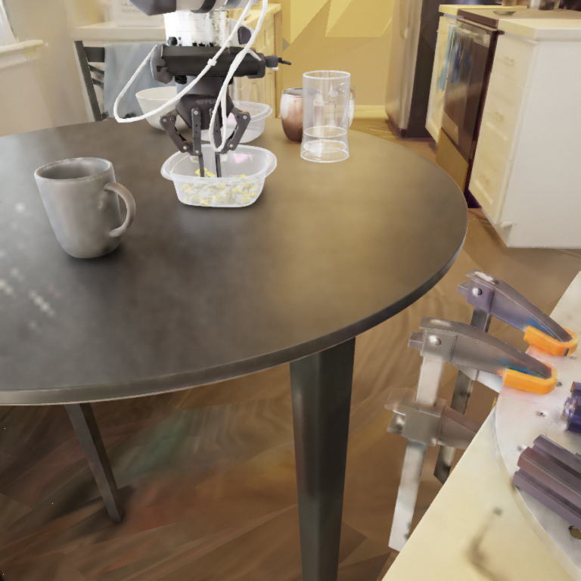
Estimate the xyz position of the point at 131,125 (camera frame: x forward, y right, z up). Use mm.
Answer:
(1238, -394, 407)

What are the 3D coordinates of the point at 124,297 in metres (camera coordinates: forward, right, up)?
(0.557, -0.185, -0.008)

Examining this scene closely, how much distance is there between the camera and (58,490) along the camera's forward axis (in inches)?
47.42

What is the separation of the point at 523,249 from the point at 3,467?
2.165 meters

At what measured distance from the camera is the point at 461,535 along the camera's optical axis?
11.35 inches

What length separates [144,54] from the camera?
1.771m

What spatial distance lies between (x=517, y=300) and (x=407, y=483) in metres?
0.207

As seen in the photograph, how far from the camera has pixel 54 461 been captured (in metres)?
1.277

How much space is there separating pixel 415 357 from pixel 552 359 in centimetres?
125.9

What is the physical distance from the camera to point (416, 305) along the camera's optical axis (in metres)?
1.898

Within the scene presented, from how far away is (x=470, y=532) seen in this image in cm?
29.0

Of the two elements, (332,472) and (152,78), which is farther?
(152,78)

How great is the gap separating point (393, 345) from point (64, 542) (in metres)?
1.093

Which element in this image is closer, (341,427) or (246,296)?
(246,296)

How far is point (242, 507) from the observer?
116.7 centimetres

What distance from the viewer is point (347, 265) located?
24.33 inches

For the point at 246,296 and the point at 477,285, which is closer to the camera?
the point at 477,285

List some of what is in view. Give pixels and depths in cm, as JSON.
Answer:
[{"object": "gray mug", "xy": [79, 202], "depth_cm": 58.6}, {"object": "clear mug", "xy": [337, 99], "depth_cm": 91.3}]
